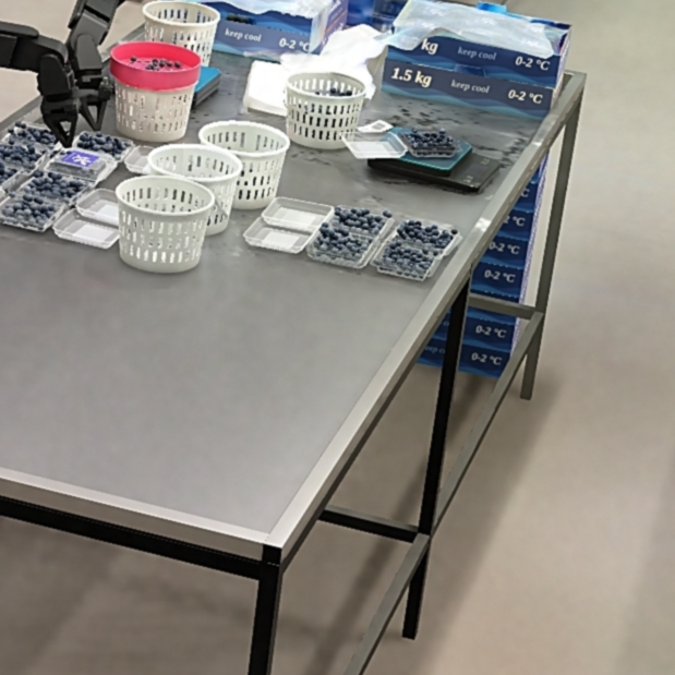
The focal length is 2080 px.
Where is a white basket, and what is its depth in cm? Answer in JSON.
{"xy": [196, 31], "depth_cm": 473.8}
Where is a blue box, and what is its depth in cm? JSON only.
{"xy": [519, 100], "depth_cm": 477.8}
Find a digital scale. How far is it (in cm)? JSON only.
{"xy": [477, 168], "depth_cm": 438.5}
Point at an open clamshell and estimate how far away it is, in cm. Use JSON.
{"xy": [85, 229], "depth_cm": 387.7}
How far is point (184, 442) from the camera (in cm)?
318.5
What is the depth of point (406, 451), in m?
5.03
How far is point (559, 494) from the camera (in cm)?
493.2
